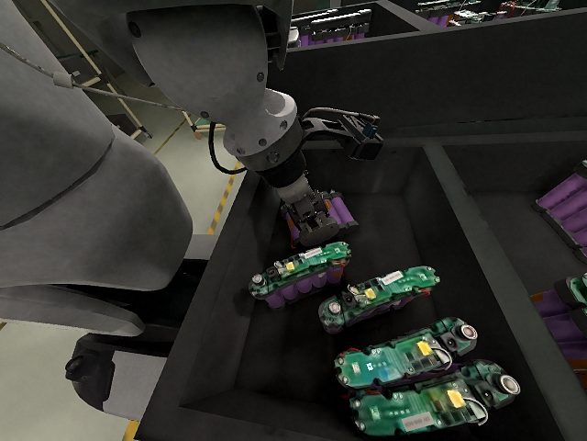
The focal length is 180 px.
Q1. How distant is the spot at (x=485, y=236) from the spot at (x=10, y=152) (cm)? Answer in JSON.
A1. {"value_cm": 39.5}

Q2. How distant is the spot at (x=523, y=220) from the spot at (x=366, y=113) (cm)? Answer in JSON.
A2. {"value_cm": 29.9}

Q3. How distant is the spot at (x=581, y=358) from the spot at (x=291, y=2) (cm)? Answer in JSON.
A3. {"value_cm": 33.2}

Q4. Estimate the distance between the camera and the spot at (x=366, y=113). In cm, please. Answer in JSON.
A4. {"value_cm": 30.1}

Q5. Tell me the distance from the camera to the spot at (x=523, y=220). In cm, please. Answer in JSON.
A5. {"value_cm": 29.0}

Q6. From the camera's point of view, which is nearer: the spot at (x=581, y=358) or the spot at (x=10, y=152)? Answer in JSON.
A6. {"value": "spot at (x=10, y=152)"}

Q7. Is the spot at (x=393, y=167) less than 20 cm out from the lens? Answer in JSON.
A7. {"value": false}

